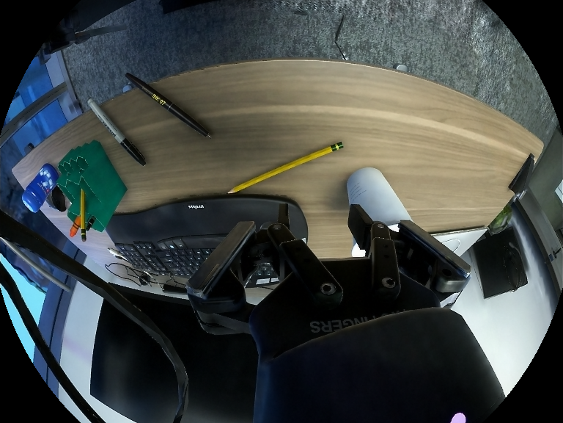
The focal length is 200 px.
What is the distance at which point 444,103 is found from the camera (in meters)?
0.17

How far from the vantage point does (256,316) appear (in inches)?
2.59

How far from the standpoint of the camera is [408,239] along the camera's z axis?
0.11m

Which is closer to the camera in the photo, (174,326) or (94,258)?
(174,326)

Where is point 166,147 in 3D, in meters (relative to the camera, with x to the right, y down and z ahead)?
(-0.153, -0.086, 0.229)

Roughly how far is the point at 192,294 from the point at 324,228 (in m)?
0.32

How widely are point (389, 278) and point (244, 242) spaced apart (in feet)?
0.24

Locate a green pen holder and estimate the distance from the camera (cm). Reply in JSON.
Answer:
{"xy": [102, 178], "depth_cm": 22.1}

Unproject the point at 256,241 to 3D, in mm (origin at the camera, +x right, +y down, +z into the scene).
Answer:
(-15, 17, 115)

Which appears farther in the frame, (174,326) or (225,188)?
(174,326)

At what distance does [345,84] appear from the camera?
0.17 meters

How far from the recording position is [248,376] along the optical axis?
0.35 meters

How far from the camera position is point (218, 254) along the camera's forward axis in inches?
3.44

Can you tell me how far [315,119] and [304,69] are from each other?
59 millimetres

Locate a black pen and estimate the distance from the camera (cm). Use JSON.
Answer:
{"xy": [165, 101], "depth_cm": 17.2}

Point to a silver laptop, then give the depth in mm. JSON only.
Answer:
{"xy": [459, 233], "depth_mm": 366}

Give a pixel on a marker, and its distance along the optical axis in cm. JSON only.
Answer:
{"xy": [106, 119], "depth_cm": 17.4}

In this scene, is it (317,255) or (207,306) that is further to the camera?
(317,255)

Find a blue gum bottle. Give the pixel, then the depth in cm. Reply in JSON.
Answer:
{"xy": [56, 175], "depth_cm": 22.7}

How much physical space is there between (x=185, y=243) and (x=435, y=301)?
37.3 cm

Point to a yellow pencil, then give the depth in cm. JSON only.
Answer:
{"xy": [282, 169], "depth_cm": 25.4}

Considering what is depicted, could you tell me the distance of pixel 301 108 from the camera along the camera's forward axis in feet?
0.65

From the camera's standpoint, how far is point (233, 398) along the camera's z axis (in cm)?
31.3
